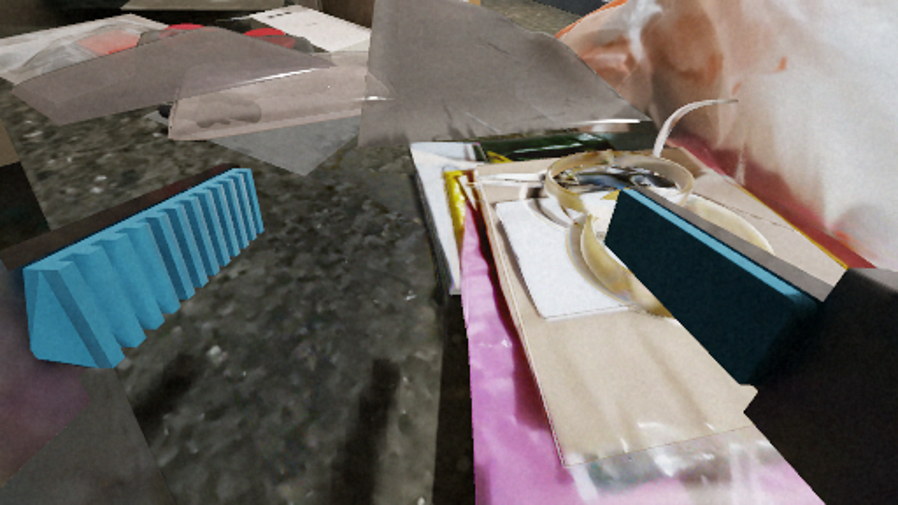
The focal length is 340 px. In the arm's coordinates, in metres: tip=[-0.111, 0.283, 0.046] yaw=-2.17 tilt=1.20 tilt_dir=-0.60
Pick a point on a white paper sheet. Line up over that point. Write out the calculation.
White paper sheet: pixel (551, 279)
Spot straight below the gripper: (429, 386)
Error right in the picture ~ 0.070 m
Error up in the picture ~ 0.053 m
Picture right, in the arm's axes = (cos(yaw), sin(yaw)) = (cos(-2.17), sin(-2.17)) = (-0.564, -0.826)
Picture up, in the arm's axes = (-sin(yaw), cos(yaw)) = (0.826, -0.564)
Move = error right * picture right + error up * picture up = 0.070 * (-0.564, -0.826) + 0.053 * (0.826, -0.564) = (0.004, -0.088) m
Goal = tip + move = (-0.111, 0.283) + (0.004, -0.088) = (-0.107, 0.195) m
Length of the move = sqrt(0.004**2 + (-0.088)**2) = 0.088 m
Lined up to begin with (within 0.02 m)? 0.088 >= 0.02, so no
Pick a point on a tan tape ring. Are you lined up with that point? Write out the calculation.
Tan tape ring: pixel (602, 206)
Spot straight below the gripper: (429, 386)
Error right in the picture ~ 0.102 m
Error up in the picture ~ 0.092 m
Picture right, in the arm's axes = (cos(yaw), sin(yaw)) = (cos(-2.17), sin(-2.17)) = (-0.564, -0.826)
Picture up, in the arm's axes = (-sin(yaw), cos(yaw)) = (0.826, -0.564)
Move = error right * picture right + error up * picture up = 0.102 * (-0.564, -0.826) + 0.092 * (0.826, -0.564) = (0.018, -0.136) m
Goal = tip + move = (-0.111, 0.283) + (0.018, -0.136) = (-0.093, 0.147) m
Length of the move = sqrt(0.018**2 + (-0.136)**2) = 0.137 m
Lined up (within 0.02 m)? 0.137 >= 0.02, so no
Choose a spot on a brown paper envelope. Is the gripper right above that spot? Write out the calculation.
Brown paper envelope: pixel (676, 390)
Spot straight below the gripper: (429, 386)
Error right in the picture ~ 0.113 m
Error up in the picture ~ -0.013 m
Picture right, in the arm's axes = (cos(yaw), sin(yaw)) = (cos(-2.17), sin(-2.17)) = (-0.564, -0.826)
Picture up, in the arm's axes = (-sin(yaw), cos(yaw)) = (0.826, -0.564)
Move = error right * picture right + error up * picture up = 0.113 * (-0.564, -0.826) + (-0.013) * (0.826, -0.564) = (-0.074, -0.086) m
Goal = tip + move = (-0.111, 0.283) + (-0.074, -0.086) = (-0.185, 0.197) m
Length of the move = sqrt((-0.074)**2 + (-0.086)**2) = 0.113 m
Lined up (within 0.02 m)? 0.113 >= 0.02, so no
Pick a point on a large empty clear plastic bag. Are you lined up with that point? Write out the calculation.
Large empty clear plastic bag: pixel (493, 92)
Spot straight below the gripper: (429, 386)
Error right in the picture ~ 0.053 m
Error up in the picture ~ 0.269 m
Picture right, in the arm's axes = (cos(yaw), sin(yaw)) = (cos(-2.17), sin(-2.17)) = (-0.564, -0.826)
Picture up, in the arm's axes = (-sin(yaw), cos(yaw)) = (0.826, -0.564)
Move = error right * picture right + error up * picture up = 0.053 * (-0.564, -0.826) + 0.269 * (0.826, -0.564) = (0.192, -0.195) m
Goal = tip + move = (-0.111, 0.283) + (0.192, -0.195) = (0.081, 0.088) m
Length of the move = sqrt(0.192**2 + (-0.195)**2) = 0.274 m
Lined up (within 0.02 m)? 0.274 >= 0.02, so no
